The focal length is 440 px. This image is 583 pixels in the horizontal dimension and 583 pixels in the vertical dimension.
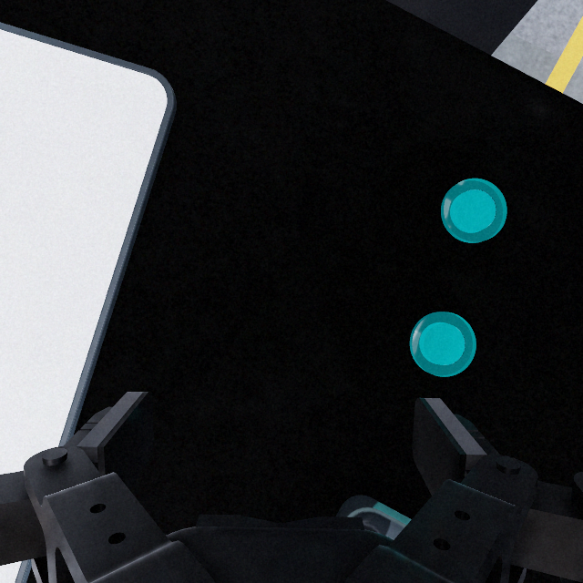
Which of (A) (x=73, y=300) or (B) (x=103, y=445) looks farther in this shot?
(A) (x=73, y=300)

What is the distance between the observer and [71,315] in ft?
0.617

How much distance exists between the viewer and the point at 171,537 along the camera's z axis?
0.250 feet

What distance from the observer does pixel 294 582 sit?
6.7 cm

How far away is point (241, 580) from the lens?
0.067 m

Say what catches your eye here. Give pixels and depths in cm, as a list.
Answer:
- teal token [432,348]: 19.1 cm

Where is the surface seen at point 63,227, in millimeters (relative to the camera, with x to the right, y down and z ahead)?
(-98, -28, 189)

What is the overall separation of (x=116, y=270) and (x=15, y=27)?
0.114 m

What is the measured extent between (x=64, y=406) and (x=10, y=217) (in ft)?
0.277

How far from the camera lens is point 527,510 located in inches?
3.52

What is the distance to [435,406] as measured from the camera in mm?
132

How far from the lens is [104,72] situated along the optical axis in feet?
0.629

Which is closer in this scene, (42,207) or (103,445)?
(103,445)

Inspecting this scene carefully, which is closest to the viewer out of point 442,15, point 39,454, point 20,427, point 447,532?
point 447,532

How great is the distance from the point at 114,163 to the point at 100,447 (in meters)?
0.130

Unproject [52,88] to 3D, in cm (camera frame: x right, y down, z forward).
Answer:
(-10.4, -8.8, 19.1)

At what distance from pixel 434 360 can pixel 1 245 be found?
19.3 cm

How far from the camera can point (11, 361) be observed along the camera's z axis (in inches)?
7.35
